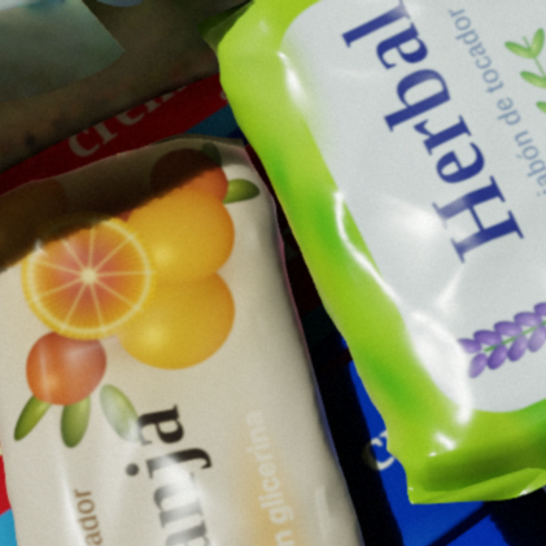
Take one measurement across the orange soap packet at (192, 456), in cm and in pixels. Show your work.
Actual size ≈ 5.2 cm
Opposite edges: (13, 515), (325, 414)
Size in the image = √((325 − 13)² + (515 − 414)²) = 328 px
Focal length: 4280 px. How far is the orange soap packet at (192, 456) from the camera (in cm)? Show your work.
Depth = focal length × actual size ÷ size in the image = 4280 × 5.2 ÷ 328 = 67.9 cm
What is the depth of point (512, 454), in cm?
65.3
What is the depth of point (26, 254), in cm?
69.7
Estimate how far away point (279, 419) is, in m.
0.682
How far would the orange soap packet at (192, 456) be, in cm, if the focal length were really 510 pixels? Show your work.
Depth = focal length × actual size ÷ size in the image = 510 × 5.2 ÷ 328 = 8.1 cm
